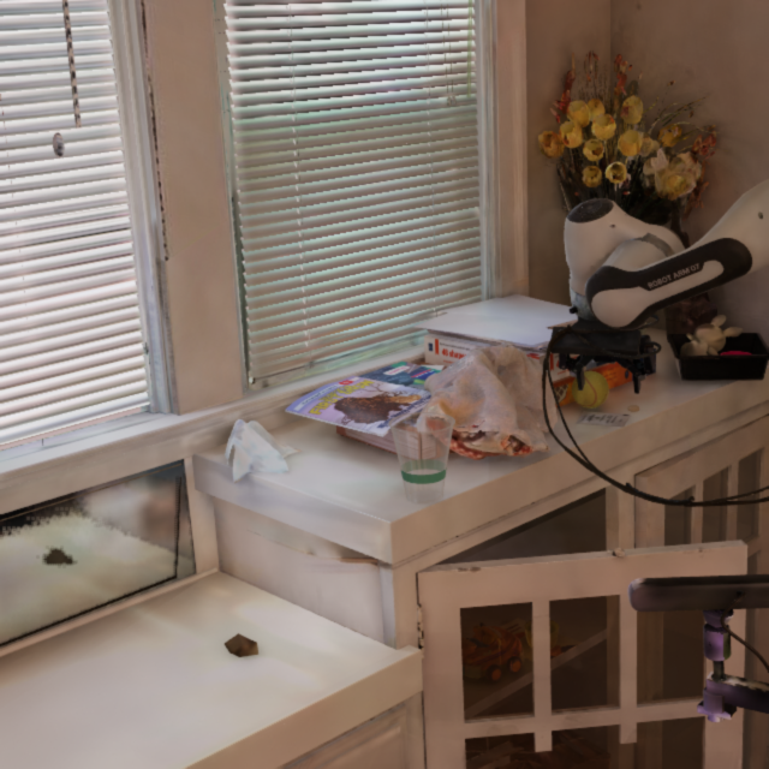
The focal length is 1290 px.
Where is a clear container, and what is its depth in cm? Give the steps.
Pixel: (425, 483)
Endpoints: (421, 412), (421, 503)
Apparent size = 503 − 412 = 91 px
True size ≈ 13.2 cm
Depth = focal length × true size ÷ apparent size = 1290 × 13.2 ÷ 91 = 187.1 cm
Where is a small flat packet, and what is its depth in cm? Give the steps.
Pixel: (601, 416)
Endpoints: (579, 417), (626, 421)
Apparent size = √((626 − 579)² + (421 − 417)²) = 47 px
True size ≈ 8.0 cm
Depth = focal length × true size ÷ apparent size = 1290 × 8.0 ÷ 47 = 219.6 cm
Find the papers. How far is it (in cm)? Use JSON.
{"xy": [518, 319], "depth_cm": 233.6}
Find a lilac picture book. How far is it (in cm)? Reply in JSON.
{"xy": [374, 400], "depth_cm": 207.5}
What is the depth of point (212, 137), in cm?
198.8
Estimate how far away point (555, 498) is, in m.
2.049
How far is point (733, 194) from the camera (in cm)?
253.1
